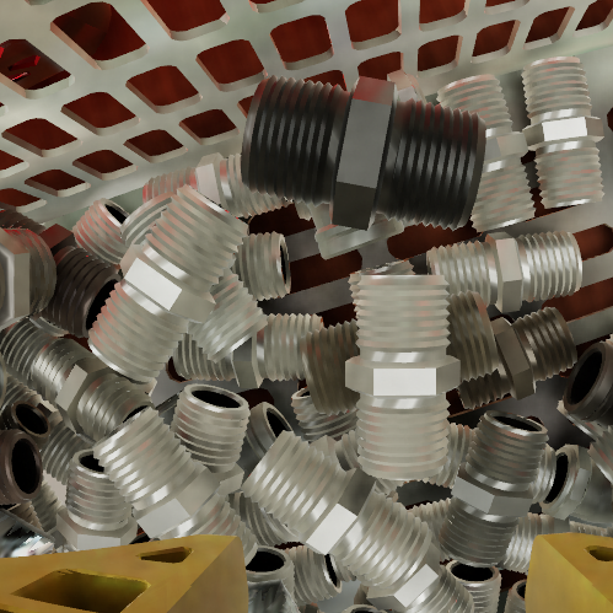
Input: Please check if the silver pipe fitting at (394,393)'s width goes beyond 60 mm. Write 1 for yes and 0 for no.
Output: 0
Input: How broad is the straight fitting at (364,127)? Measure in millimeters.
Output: Roughly 31 mm
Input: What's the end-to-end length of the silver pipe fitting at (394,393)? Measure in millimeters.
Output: Roughly 42 mm
